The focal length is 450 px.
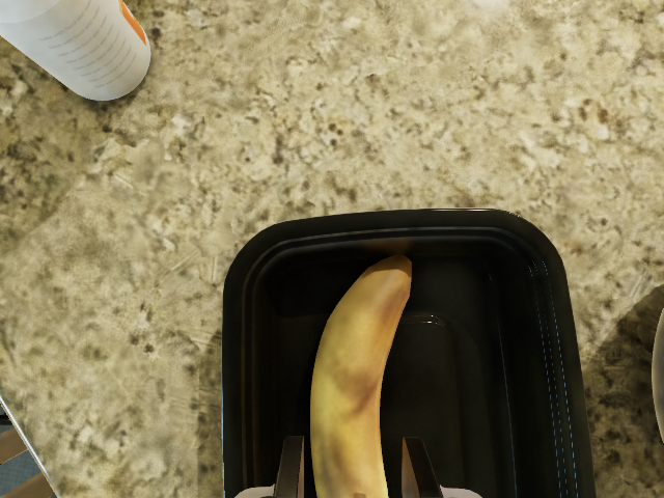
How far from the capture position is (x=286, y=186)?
0.775 ft

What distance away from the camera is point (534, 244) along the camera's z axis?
0.190 meters

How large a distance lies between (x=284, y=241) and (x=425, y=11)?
0.155m

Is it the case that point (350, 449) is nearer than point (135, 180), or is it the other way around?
point (350, 449)

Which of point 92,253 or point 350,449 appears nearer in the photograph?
point 350,449

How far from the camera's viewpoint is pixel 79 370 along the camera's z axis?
8.95 inches

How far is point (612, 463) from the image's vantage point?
0.732 feet

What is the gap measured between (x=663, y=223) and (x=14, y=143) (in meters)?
0.346

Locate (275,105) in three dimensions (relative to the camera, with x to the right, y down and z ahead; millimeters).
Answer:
(-30, -77, 240)

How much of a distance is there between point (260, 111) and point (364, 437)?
0.171 metres

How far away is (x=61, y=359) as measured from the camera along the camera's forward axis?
228 mm

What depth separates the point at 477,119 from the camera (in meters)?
0.240

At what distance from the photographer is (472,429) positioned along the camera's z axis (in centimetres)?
22.3

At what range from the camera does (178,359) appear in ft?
0.748

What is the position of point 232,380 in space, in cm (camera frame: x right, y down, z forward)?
(-4.1, 5.4, 18.4)

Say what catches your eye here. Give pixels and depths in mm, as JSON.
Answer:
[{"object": "ripe banana", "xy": [358, 464], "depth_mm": 193}]

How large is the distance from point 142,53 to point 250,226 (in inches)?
4.11
